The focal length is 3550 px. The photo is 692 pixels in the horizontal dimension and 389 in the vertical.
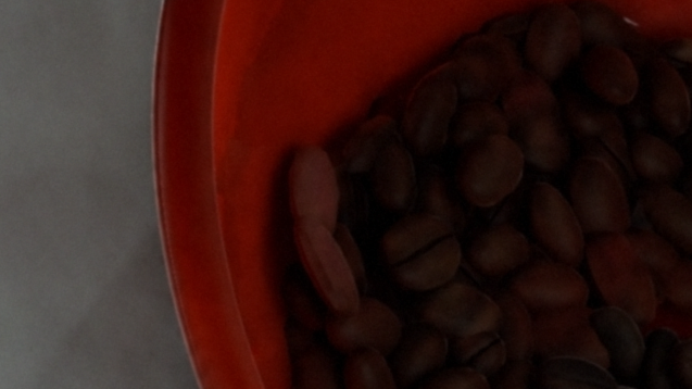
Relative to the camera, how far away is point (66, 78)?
0.435 meters

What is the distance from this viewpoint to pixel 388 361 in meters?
0.428

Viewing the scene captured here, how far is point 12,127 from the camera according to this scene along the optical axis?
0.430 meters

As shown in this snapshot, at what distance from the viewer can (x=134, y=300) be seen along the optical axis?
42.8 cm

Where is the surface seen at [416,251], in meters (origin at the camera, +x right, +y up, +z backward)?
(0.009, -0.007, -0.431)

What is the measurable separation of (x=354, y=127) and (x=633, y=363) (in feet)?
0.150

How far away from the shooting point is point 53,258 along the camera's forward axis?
426mm

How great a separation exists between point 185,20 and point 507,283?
0.079 meters

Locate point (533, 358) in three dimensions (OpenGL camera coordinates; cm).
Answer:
(2.3, -2.0, -43.8)

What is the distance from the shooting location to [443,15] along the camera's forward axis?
0.451 m

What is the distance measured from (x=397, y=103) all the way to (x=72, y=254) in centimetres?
4.6

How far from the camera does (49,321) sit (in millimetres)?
423

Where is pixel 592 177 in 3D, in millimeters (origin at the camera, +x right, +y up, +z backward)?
(31, 2, -448)

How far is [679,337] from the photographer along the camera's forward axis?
0.452 meters

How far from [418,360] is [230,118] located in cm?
3.8

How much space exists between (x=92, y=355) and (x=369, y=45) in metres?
0.054

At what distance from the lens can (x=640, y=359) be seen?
44.2 centimetres
